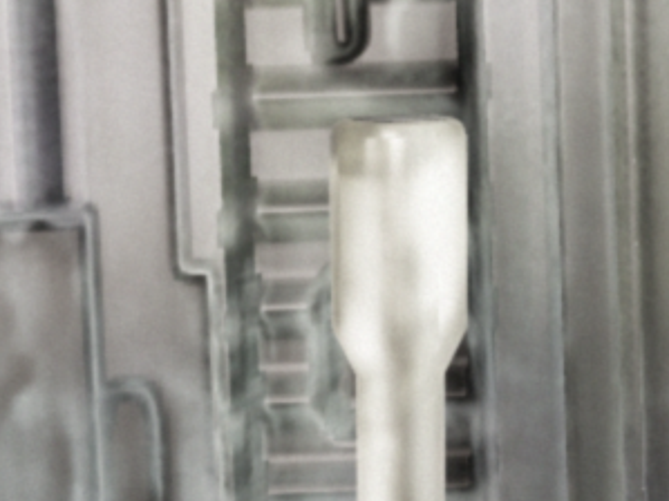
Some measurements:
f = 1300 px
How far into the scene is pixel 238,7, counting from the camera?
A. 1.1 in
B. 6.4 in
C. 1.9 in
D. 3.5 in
B.
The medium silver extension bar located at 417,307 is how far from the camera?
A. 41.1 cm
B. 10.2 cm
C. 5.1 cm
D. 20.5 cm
B.
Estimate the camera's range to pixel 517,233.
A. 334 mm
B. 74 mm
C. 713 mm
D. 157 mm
D.
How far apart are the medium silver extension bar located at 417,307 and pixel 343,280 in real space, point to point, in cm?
0.6 cm
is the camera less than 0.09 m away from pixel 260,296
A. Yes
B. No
B.
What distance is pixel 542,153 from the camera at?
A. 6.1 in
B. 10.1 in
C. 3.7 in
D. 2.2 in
A.
